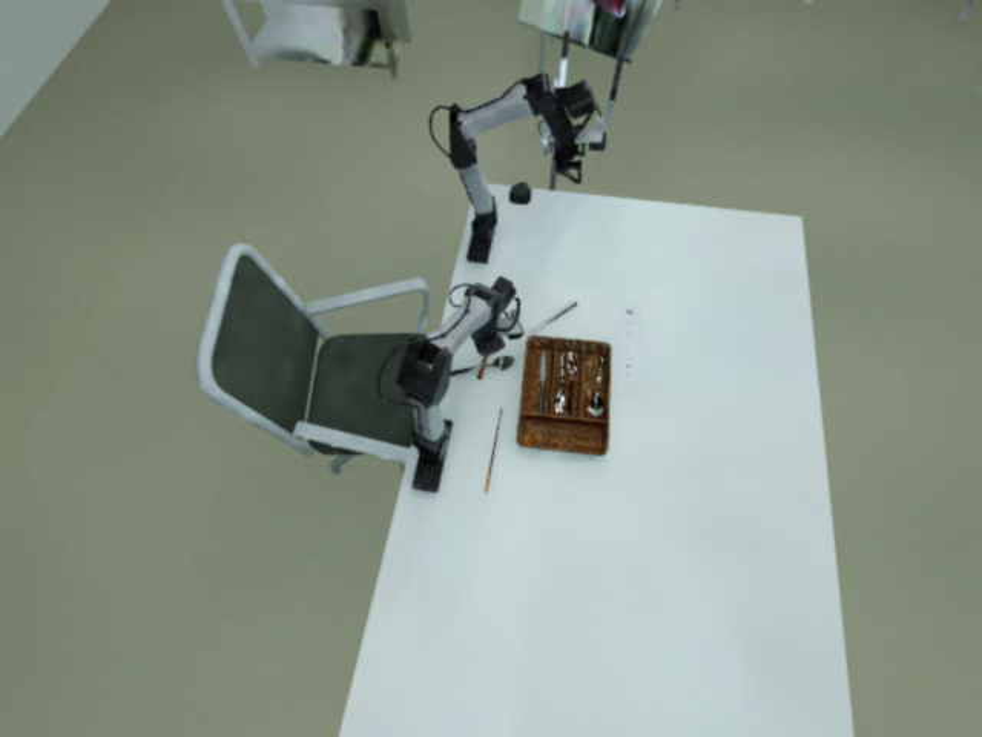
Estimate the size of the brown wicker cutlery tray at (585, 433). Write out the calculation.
Actual size ≈ 32.7 cm
Opposite edges: (561, 451), (572, 339)
Size in the image = sqrt((572 - 561)^2 + (451 - 339)^2) = 113 px
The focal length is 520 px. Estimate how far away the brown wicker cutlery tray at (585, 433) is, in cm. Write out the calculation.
Depth = focal length * actual size / size in the image = 520 * 32.7 / 113 = 150.5 cm
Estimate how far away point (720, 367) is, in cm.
149.4
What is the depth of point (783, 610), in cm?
122.2
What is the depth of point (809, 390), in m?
1.455
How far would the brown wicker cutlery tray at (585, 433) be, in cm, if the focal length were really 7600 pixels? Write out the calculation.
Depth = focal length * actual size / size in the image = 7600 * 32.7 / 113 = 2199.3 cm
